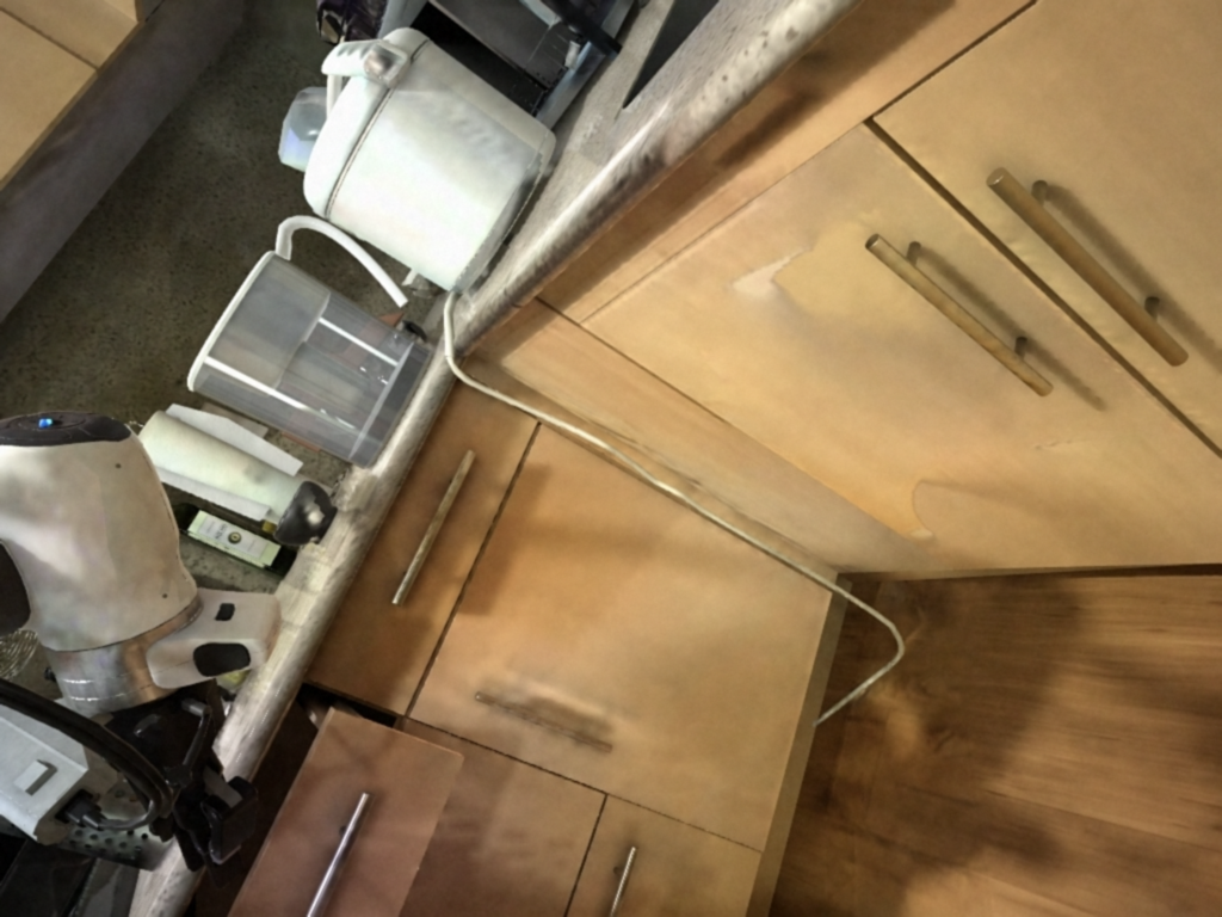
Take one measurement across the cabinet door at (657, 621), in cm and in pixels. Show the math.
Actual span ≈ 41.0 cm
Edges: (584, 784), (705, 518)
Apparent span = √((705 - 584)² + (784 - 518)²) = 292 px
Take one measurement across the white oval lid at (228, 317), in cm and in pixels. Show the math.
Actual span ≈ 19.7 cm
Edges: (188, 385), (267, 252)
Apparent span = √((267 - 188)² + (385 - 252)²) = 155 px
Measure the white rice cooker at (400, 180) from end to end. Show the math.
Actual span ≈ 24.5 cm
Edges: (365, 241), (466, 67)
Apparent span = √((466 - 365)² + (241 - 67)²) = 201 px
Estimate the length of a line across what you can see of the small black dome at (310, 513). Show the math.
Actual span ≈ 9.2 cm
Edges: (292, 545), (324, 489)
Apparent span = √((324 - 292)² + (545 - 489)²) = 64 px
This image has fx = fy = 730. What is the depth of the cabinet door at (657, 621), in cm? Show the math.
Distance from the camera = focal length × actual span / apparent span = 730 × 41.0 / 292 = 102.5 cm
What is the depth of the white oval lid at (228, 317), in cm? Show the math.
Distance from the camera = focal length × actual span / apparent span = 730 × 19.7 / 155 = 92.8 cm
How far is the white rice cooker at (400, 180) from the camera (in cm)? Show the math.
Distance from the camera = focal length × actual span / apparent span = 730 × 24.5 / 201 = 89.0 cm
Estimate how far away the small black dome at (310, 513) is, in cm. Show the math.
Distance from the camera = focal length × actual span / apparent span = 730 × 9.2 / 64 = 104.9 cm
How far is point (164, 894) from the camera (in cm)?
70.0
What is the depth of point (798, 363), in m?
0.709
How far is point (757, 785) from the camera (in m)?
1.082
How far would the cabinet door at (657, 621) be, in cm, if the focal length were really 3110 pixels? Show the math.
Distance from the camera = focal length × actual span / apparent span = 3110 × 41.0 / 292 = 436.7 cm
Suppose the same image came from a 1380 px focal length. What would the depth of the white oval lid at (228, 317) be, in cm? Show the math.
Distance from the camera = focal length × actual span / apparent span = 1380 × 19.7 / 155 = 175.4 cm
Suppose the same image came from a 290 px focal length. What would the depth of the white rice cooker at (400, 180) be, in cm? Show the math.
Distance from the camera = focal length × actual span / apparent span = 290 × 24.5 / 201 = 35.3 cm
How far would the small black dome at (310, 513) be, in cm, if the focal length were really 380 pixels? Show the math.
Distance from the camera = focal length × actual span / apparent span = 380 × 9.2 / 64 = 54.6 cm
